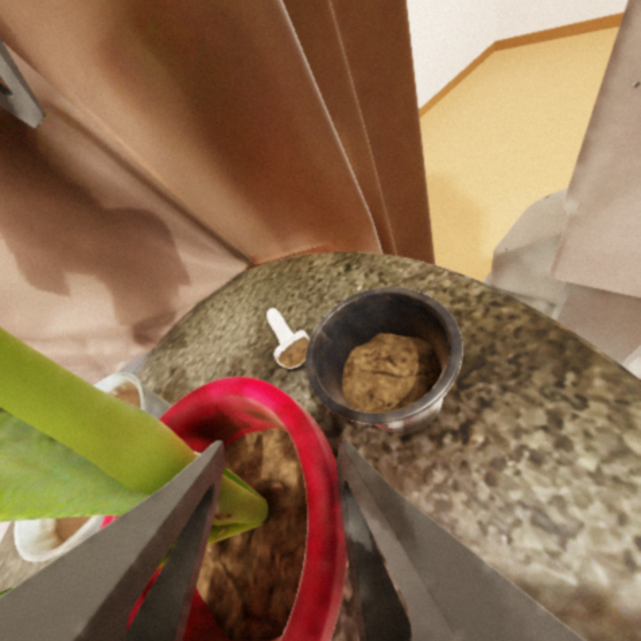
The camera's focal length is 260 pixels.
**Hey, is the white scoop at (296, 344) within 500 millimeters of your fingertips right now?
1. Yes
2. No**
1.

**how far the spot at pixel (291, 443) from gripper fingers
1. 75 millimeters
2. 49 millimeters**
1.

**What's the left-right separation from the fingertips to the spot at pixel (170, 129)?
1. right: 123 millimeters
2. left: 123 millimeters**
2.

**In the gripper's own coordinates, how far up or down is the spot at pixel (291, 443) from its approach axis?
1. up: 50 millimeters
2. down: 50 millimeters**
2.

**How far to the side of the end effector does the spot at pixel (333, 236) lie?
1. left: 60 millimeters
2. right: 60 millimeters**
2.

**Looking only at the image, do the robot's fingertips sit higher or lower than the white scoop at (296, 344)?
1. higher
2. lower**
2.

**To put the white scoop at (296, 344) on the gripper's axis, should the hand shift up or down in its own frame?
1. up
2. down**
2.

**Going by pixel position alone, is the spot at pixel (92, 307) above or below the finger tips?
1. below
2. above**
2.

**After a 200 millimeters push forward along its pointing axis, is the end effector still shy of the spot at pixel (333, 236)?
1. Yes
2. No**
1.

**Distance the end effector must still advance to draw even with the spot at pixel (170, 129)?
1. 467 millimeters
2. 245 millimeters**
2.

